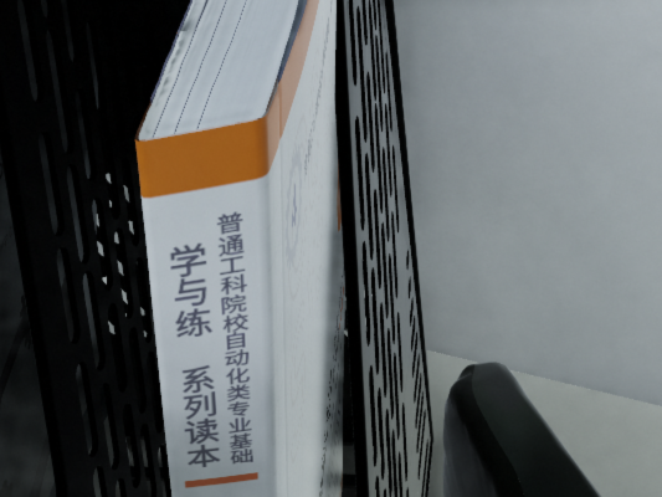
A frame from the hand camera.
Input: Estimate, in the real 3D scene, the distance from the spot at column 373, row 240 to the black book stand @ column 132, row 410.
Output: 101 millimeters.
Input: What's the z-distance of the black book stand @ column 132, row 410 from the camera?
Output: 291 millimeters.
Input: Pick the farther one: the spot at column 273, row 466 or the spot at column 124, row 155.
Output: The spot at column 124, row 155.
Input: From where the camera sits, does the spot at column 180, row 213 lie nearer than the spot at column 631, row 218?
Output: Yes.
